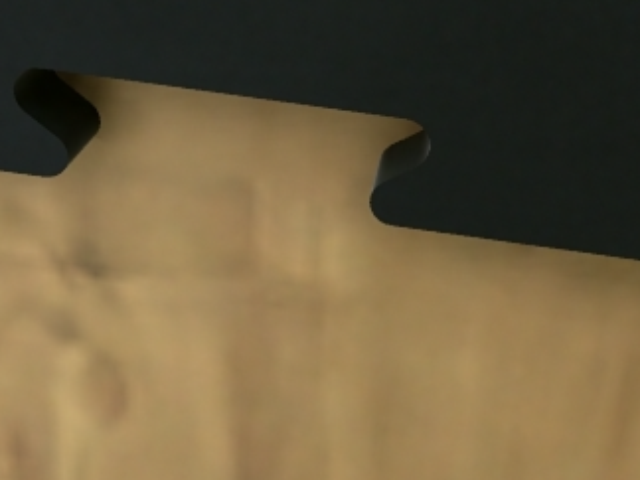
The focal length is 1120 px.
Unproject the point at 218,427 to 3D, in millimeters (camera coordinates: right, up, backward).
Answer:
(-21, -39, -233)

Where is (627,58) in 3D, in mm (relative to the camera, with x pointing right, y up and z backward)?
(47, 28, -169)

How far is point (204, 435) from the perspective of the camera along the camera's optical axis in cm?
23.5

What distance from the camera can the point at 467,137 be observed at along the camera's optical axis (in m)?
0.179

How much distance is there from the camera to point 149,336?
8.89 inches

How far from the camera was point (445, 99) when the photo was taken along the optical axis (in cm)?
17.7

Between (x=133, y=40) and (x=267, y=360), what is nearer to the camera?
(x=133, y=40)

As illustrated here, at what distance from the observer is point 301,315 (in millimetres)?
218

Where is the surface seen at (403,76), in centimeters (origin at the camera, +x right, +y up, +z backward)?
(1.3, 2.6, -17.6)

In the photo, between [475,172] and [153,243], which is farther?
[153,243]

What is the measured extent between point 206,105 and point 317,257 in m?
0.035

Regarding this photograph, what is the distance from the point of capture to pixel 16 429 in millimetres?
241

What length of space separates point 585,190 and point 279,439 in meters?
0.089

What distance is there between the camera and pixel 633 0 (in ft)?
0.543

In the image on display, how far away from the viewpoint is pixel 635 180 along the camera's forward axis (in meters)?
0.178

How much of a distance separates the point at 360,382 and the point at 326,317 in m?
0.016

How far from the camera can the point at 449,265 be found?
20.9 cm

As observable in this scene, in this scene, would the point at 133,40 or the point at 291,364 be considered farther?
the point at 291,364

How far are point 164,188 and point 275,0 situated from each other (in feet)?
0.166
